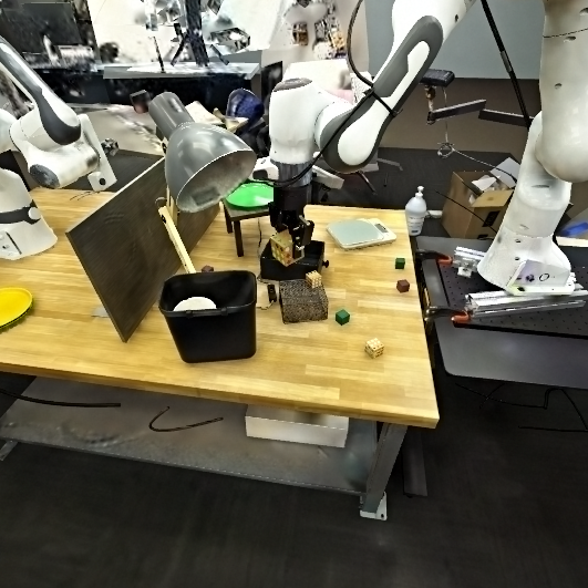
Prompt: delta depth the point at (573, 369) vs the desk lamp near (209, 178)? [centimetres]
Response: about 11.4 centimeters

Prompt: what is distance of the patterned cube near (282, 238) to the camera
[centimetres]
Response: about 84.1 centimeters

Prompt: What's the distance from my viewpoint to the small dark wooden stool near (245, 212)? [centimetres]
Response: about 106.0 centimeters

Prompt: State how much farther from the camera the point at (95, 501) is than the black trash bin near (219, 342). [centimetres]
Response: about 49.3 centimeters

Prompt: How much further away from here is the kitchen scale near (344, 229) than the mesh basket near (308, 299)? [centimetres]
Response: about 34.1 centimeters

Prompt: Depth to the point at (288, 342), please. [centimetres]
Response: about 84.5 centimeters

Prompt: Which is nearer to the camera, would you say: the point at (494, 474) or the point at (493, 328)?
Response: the point at (493, 328)

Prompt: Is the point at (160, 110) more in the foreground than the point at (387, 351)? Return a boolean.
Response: true

